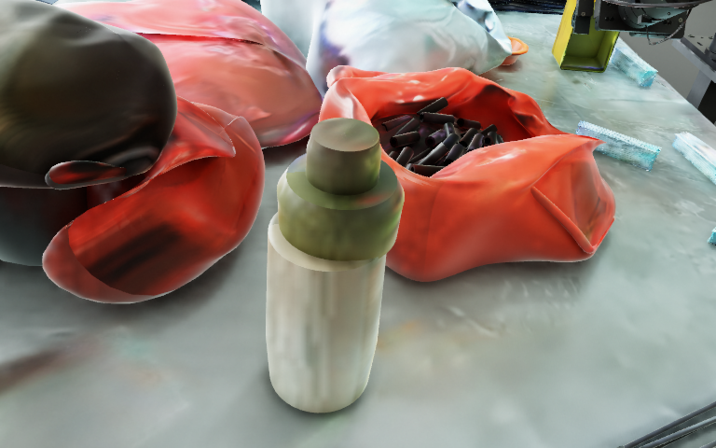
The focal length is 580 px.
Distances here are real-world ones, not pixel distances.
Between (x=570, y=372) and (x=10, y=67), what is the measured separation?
1.405ft

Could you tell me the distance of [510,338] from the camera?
460 mm

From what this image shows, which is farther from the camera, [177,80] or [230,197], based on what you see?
[177,80]

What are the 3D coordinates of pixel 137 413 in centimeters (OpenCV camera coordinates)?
(-14.5, 12.4, 38.1)

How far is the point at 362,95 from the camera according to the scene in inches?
21.45

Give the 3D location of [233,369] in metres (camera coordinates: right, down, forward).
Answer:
(-0.089, 0.104, 0.415)

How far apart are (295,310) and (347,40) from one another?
0.443m

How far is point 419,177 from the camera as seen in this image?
0.448 meters

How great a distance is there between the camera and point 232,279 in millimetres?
487

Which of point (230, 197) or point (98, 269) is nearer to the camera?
point (98, 269)

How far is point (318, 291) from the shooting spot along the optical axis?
12.59 inches

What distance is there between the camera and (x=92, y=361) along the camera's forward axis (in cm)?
41.0

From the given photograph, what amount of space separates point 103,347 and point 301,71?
0.394 meters

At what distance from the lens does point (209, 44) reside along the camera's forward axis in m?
0.660

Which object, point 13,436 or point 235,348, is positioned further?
point 235,348

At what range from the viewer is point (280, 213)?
323mm

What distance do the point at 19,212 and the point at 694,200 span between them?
66.2cm

